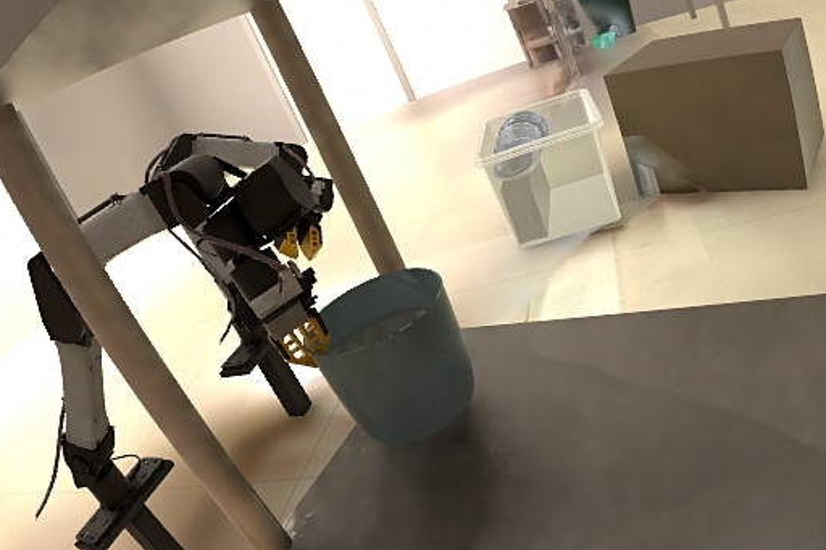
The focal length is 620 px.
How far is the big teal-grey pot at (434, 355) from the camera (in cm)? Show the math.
Real span ≈ 16.3 cm
Edge pixels: (332, 390), (459, 327)
Span in the image = sqrt((459 - 332)^2 + (390 - 327)^2) = 142 px
Depth = focal length * real span / span in the image = 620 * 16.3 / 142 = 71.2 cm
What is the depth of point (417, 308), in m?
0.810
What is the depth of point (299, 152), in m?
1.208
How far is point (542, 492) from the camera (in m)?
0.612
